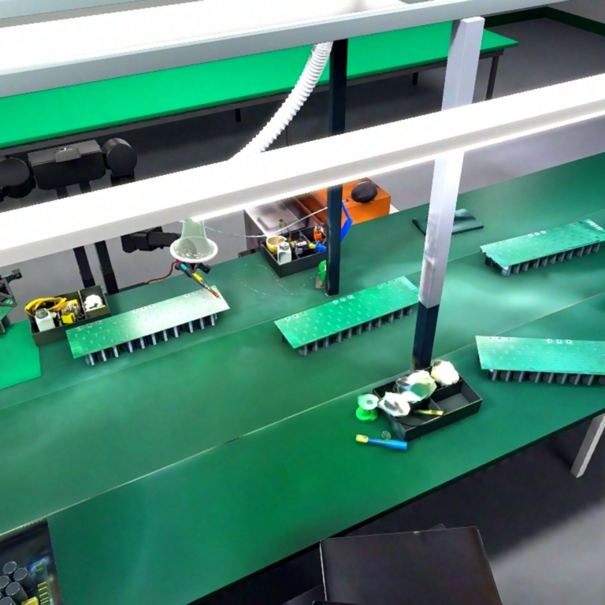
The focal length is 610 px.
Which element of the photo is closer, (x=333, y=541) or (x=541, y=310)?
(x=333, y=541)

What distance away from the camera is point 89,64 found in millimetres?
1074

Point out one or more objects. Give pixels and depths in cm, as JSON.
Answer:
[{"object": "black upright post", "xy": [337, 236], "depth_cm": 233.0}, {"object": "extraction hose", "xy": [307, 79], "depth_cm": 187.2}, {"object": "circuit board", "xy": [191, 308], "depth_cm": 234.7}]

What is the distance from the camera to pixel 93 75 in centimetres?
108.7

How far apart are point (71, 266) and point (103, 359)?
6.293 ft

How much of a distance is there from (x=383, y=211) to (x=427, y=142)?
188.7cm

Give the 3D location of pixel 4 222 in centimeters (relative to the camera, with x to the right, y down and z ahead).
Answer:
(-49.7, -13.3, 101.5)

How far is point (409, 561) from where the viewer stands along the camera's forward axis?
4.943 ft

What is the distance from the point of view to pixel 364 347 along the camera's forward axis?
226.0cm

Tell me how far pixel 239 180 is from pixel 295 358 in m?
1.190

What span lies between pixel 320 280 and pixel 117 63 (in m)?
1.572

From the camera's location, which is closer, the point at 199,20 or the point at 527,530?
the point at 199,20

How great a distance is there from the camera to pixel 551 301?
2.447 meters

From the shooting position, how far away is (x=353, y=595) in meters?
1.443

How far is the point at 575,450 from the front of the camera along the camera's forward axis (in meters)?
2.743

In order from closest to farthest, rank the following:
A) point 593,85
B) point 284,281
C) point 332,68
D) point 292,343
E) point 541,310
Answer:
point 593,85 → point 332,68 → point 292,343 → point 541,310 → point 284,281

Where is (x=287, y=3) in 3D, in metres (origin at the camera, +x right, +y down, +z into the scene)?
(-0.038, -0.787, 1.605)

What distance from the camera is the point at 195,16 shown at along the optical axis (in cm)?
152.0
